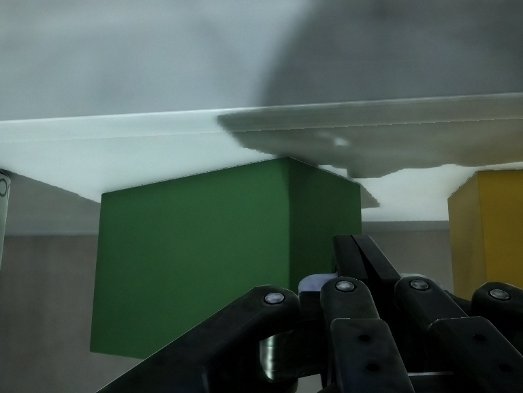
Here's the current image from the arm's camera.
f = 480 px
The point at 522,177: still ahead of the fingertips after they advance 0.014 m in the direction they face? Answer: yep
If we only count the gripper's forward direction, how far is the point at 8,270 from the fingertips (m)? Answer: approximately 0.260 m
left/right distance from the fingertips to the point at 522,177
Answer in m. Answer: right 0.076 m
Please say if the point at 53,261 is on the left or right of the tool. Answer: left
